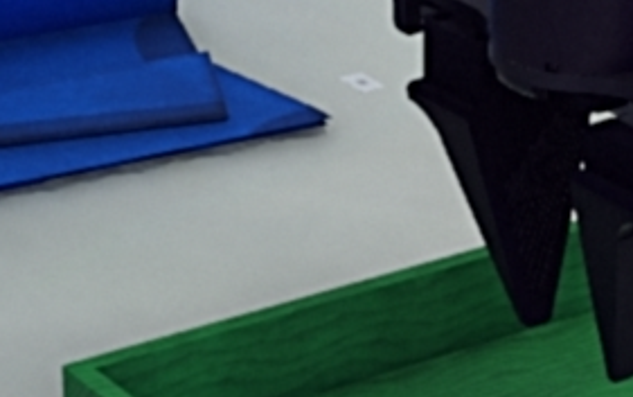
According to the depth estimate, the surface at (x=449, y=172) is 123.2 cm from the camera.
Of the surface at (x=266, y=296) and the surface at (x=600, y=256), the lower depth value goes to the surface at (x=600, y=256).
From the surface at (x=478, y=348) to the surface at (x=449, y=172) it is 17.0 cm.
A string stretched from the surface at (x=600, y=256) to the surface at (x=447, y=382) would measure 21.0 cm.
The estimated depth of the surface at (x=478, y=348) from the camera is 107.5 cm.
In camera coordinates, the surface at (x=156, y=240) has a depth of 116.8 cm.
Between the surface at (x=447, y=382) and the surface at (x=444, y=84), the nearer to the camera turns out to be the surface at (x=444, y=84).
